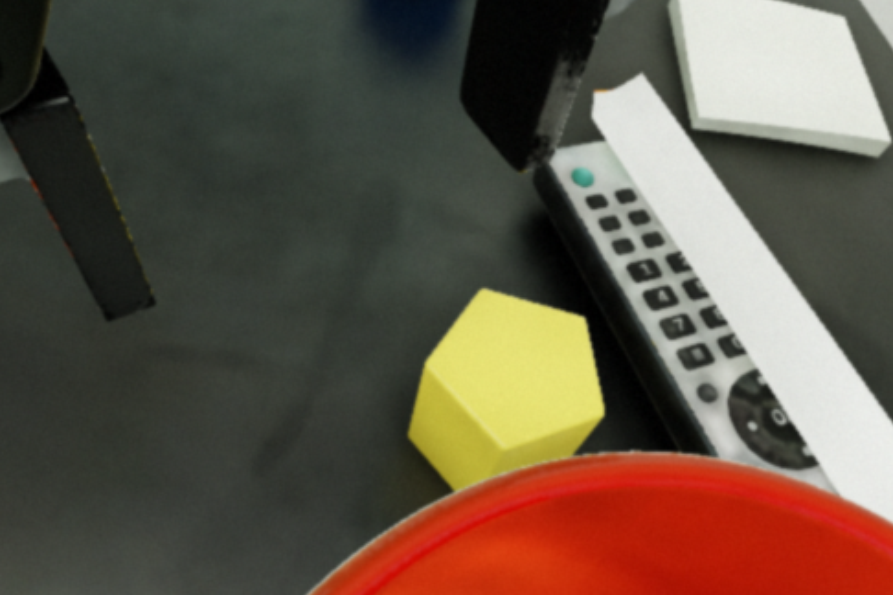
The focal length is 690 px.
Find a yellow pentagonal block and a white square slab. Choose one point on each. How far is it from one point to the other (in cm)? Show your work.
Yellow pentagonal block: at (519, 375), depth ≈ 15.1 cm
White square slab: at (728, 52), depth ≈ 27.7 cm
Difference across the image ≈ 16.1 cm
Depth difference = 27.7 - 15.1 = 12.6 cm
Total distance = √(difference across the image² + depth difference²) = √(16.1² + 12.6²) = 20.4 cm
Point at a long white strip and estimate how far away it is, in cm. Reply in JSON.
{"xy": [829, 392], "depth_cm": 18.1}
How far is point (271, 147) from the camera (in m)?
0.225
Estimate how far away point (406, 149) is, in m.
0.234
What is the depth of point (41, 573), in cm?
15.3
